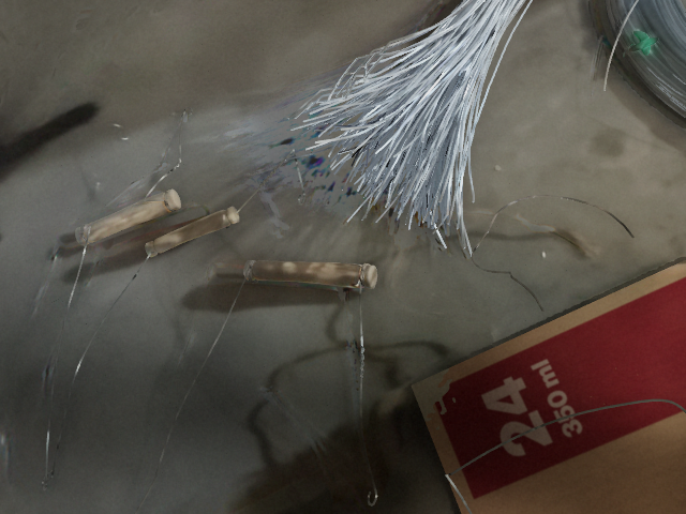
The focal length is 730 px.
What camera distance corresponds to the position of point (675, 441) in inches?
17.65

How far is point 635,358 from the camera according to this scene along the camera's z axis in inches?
18.79

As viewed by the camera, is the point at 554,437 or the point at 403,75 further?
the point at 403,75

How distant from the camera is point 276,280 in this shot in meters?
0.599

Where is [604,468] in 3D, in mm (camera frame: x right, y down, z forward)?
(162, 131, 456)

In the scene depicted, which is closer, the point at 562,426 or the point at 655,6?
the point at 562,426

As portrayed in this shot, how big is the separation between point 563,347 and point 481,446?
86 mm

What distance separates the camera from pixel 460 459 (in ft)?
1.603

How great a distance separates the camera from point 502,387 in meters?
0.500

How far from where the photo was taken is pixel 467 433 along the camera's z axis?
0.494 m

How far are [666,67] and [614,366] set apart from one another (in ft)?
0.758

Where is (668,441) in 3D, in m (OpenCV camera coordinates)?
(0.199, 0.113, 0.450)

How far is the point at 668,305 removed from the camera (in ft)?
1.588

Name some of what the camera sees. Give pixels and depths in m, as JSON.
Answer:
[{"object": "tan rod", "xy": [311, 271], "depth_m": 0.581}]

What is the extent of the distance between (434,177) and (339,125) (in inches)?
3.33

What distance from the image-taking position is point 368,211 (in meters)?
0.585

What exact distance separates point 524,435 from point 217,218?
31.8 cm

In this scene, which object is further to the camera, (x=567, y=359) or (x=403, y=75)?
(x=403, y=75)
